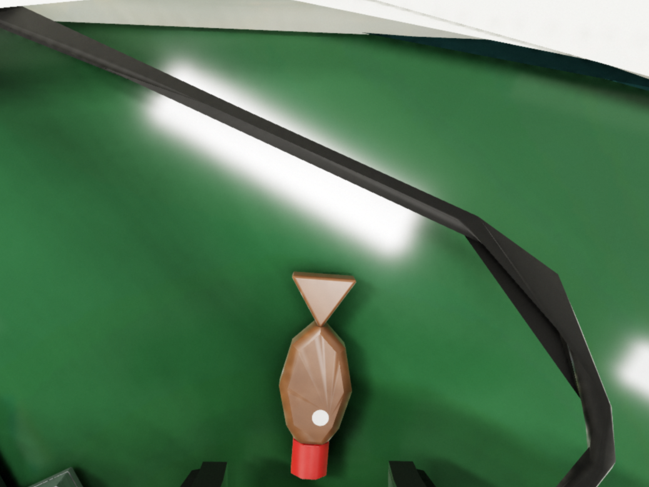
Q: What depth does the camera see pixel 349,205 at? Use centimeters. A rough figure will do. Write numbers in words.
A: Twenty centimetres.
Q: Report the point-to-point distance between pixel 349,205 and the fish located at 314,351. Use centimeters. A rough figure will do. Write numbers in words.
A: Four centimetres.
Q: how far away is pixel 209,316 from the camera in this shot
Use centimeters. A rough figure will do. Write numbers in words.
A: Twenty centimetres.
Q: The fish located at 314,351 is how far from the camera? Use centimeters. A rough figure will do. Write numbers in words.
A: Nineteen centimetres.
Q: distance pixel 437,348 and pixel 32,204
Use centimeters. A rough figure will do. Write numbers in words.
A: Thirteen centimetres.
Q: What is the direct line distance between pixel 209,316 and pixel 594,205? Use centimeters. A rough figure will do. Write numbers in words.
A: Twelve centimetres.
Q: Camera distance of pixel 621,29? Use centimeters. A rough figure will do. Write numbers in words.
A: Sixteen centimetres.
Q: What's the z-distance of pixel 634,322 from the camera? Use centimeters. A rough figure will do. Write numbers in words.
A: Twenty centimetres.
